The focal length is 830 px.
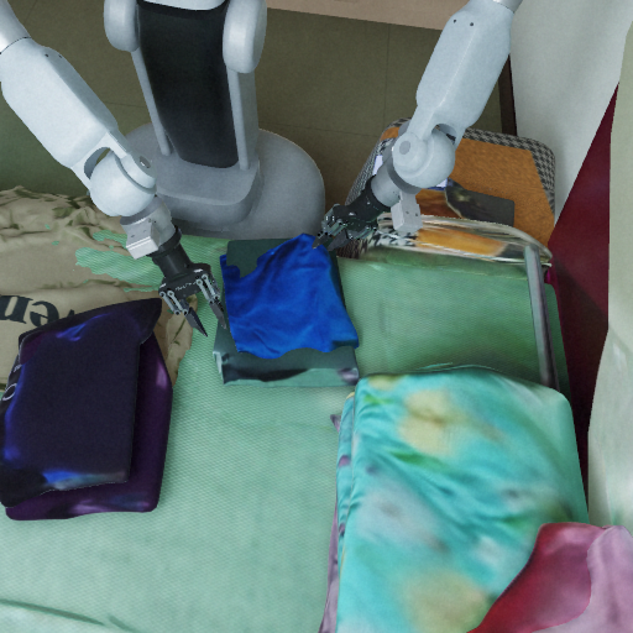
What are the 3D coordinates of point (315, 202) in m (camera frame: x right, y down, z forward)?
(-0.001, -0.275, 2.001)

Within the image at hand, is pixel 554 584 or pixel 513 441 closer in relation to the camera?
pixel 554 584

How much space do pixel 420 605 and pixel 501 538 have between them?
0.142 metres

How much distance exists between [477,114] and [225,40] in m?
0.469

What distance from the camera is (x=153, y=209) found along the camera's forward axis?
4.165ft

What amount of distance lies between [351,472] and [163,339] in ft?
1.409

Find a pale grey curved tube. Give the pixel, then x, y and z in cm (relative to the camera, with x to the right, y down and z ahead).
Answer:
(485, 225), at (33.4, -18.0, 164.8)

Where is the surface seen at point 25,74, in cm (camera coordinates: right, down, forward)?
(-42.1, -35.0, 120.5)

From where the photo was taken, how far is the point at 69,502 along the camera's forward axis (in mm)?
1234

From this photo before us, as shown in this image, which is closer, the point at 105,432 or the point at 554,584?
the point at 554,584

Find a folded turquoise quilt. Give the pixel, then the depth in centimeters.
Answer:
[423, 531], 112.5 centimeters

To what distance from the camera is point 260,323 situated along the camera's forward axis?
148.1cm

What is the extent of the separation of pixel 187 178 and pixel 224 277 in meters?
0.404

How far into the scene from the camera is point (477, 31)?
4.032ft

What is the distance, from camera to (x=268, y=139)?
2098mm

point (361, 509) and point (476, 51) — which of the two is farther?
point (476, 51)

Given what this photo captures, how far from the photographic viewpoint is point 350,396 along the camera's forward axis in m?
1.360

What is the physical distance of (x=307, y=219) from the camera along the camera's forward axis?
6.413ft

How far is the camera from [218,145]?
5.756 feet
